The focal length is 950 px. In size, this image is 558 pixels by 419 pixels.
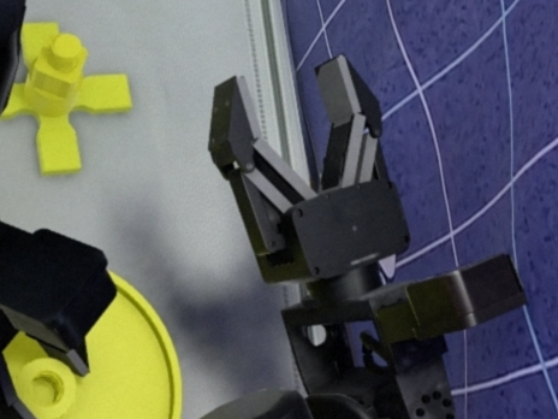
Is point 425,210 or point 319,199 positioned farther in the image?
point 425,210

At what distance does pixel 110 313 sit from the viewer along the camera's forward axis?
0.69 meters

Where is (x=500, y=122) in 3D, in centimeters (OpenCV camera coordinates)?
(13.2, -5.2, 56.2)

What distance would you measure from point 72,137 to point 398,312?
1.154 feet

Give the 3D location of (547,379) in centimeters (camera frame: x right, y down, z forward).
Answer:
(14.3, 9.0, 50.7)

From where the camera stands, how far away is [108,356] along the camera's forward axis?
2.212ft

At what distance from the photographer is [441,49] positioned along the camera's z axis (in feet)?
2.08

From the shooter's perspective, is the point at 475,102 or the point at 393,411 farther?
the point at 475,102

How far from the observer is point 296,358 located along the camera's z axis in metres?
0.61

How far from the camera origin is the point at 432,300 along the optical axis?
1.584 ft

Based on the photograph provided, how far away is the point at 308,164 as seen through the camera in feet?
2.81

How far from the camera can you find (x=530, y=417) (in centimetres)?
52.5

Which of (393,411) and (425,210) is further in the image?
(425,210)

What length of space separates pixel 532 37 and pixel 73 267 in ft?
0.90

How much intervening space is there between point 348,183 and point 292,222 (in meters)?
0.06

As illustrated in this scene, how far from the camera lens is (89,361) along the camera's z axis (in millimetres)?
668

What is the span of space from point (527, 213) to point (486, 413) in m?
0.13
